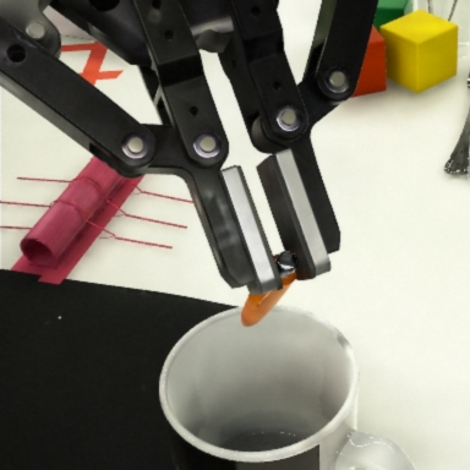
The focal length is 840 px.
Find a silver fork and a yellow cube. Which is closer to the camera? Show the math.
Silver fork: at (460, 164), depth ≈ 65.2 cm
Yellow cube: at (422, 38), depth ≈ 71.9 cm
Comparison: 65.2 < 71.9
Closer to the camera: silver fork
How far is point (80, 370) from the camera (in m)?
0.518
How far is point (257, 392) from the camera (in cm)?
44.0
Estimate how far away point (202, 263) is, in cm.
59.0
